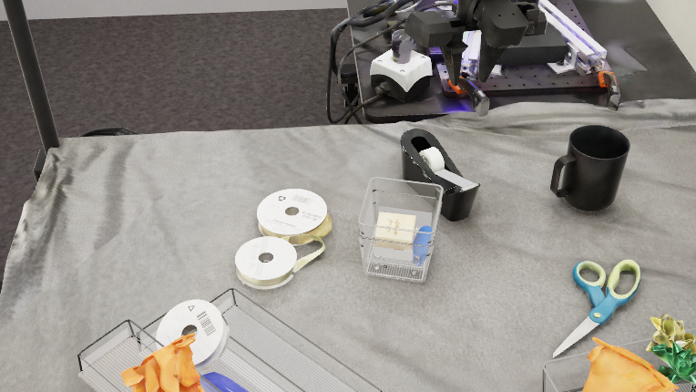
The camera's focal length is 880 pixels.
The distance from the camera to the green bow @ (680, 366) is ninety-six centimetres.
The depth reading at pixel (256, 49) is three hundred three centimetres.
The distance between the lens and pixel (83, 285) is one hundred seventeen centimetres.
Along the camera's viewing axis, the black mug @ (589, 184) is one hundred twenty-four centimetres out.
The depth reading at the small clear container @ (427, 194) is one hundred eighteen centimetres.
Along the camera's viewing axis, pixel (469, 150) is one hundred forty centimetres out.
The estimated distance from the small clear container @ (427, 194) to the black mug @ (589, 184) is twenty-four centimetres.
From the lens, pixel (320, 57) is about two hundred ninety-nine centimetres away.
